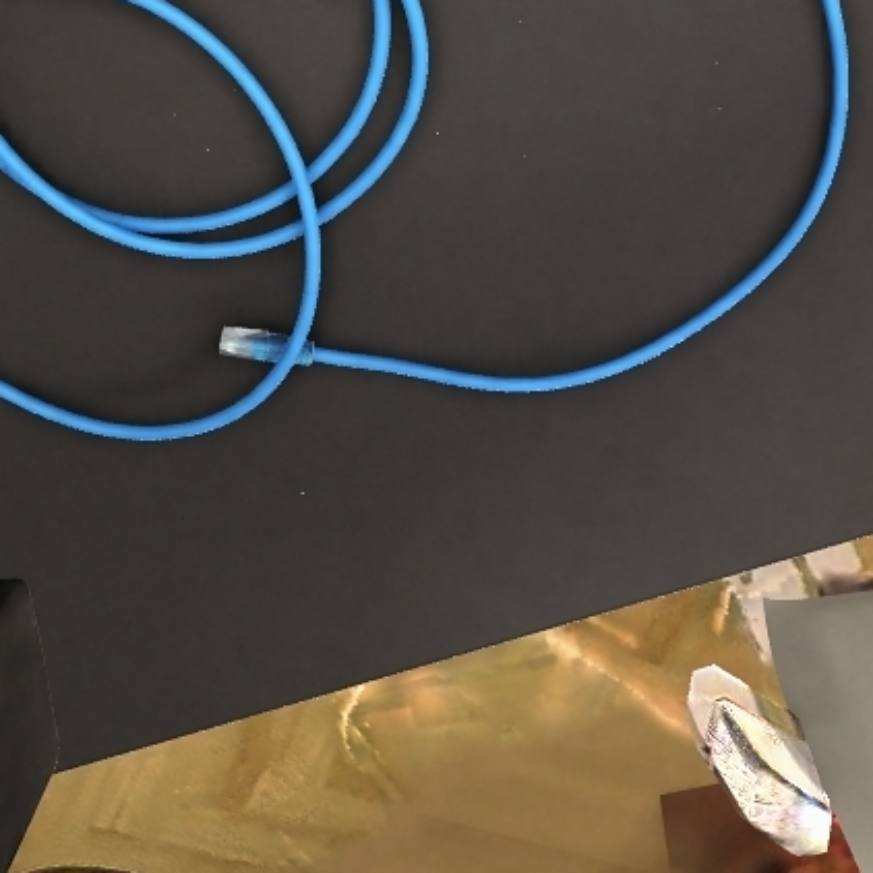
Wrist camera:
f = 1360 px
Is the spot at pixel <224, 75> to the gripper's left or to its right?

left

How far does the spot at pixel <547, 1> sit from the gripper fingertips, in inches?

around 16.6 inches

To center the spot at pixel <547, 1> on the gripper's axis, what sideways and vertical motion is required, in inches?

left: 0.3 inches / down: 1.4 inches

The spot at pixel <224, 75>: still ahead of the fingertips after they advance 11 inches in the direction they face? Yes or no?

yes

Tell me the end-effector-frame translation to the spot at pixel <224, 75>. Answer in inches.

left: 5.3 inches / down: 2.5 inches / forward: 16.3 inches

